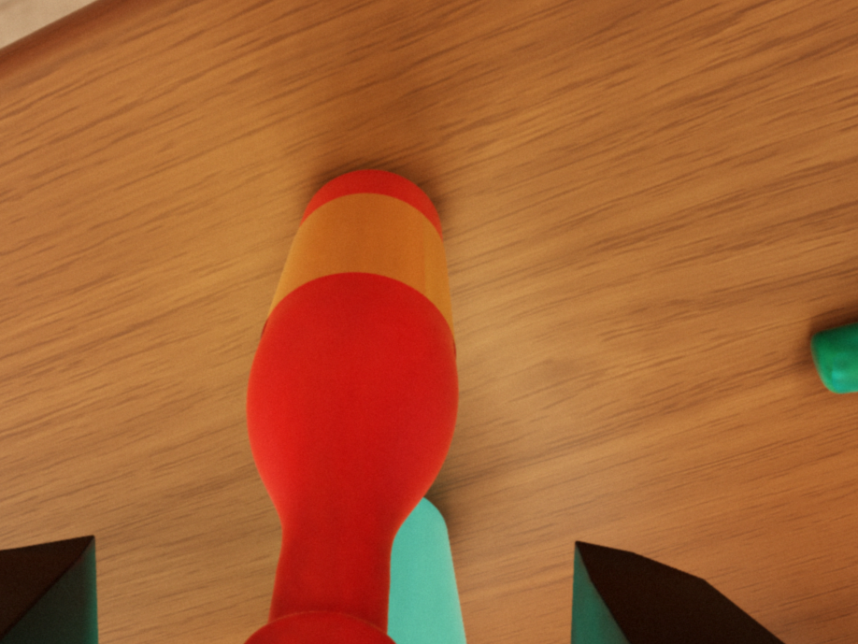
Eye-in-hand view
Q: Where do I need to move, side to side and up and down, to be pointing at the red ketchup bottle at (391, 408)? In m, please.
A: right by 0.006, up by 0.021
Q: How far from the tips of my gripper is the spot at pixel (23, 177)? In m, please. Digits only.
A: 0.125
Q: What's the approach distance from the fingertips to the red ketchup bottle at (391, 408)? In m, please. Digits only.
A: 0.014
Q: The spot at pixel (392, 630): nearer than 0.1 metres to the end effector's fingertips? Reply YES or NO.
A: YES
